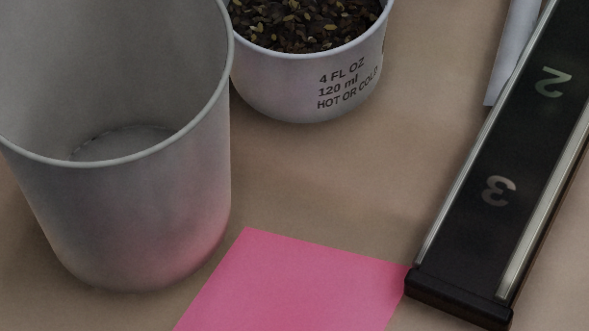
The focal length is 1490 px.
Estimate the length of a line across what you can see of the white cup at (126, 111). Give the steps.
True span ≈ 9.5 cm
Endpoints: (14, 177), (234, 49)
Span in the image = √((234 - 14)² + (177 - 49)²) = 255 px
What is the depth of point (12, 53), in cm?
59.1
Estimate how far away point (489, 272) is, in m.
0.600
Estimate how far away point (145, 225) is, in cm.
57.1
